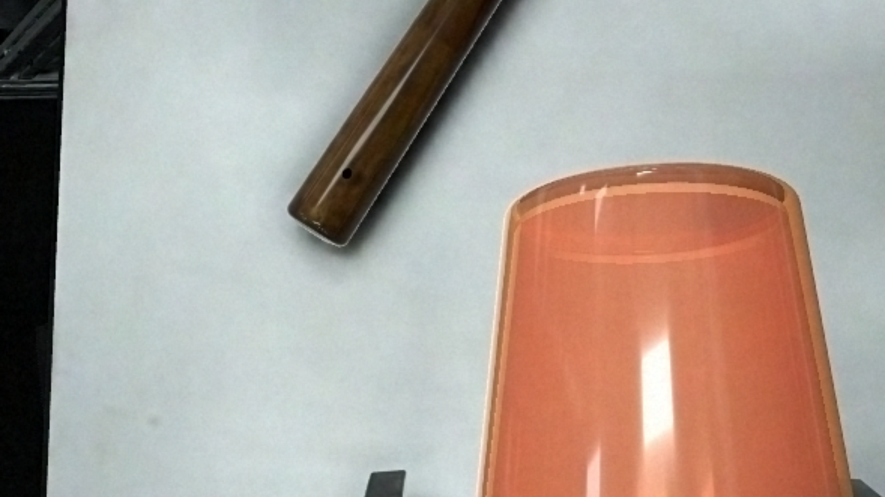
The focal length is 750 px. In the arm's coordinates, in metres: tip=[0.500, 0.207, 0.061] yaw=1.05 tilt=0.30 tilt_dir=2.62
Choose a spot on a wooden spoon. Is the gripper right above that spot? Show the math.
Wooden spoon: pixel (444, 35)
Going straight down, the gripper lands at: (595, 483)
Error right in the image ≈ -0.038 m
Error up in the image ≈ 0.104 m
Image right, in the arm's axes = (cos(yaw), sin(yaw)) = (cos(1.05), sin(1.05)) = (0.498, 0.867)
Image up, in the arm's axes = (-sin(yaw), cos(yaw)) = (-0.867, 0.498)
Move = error right × image right + error up × image up = -0.038 × (0.498, 0.867) + 0.104 × (-0.867, 0.498) = (-0.109, 0.019) m
Goal = tip + move = (0.500, 0.207) + (-0.109, 0.019) = (0.391, 0.226) m
Distance to move = √((-0.109)² + 0.019²) = 0.111 m
Lined up (within 0.02 m)? 0.111 ≥ 0.02, so no
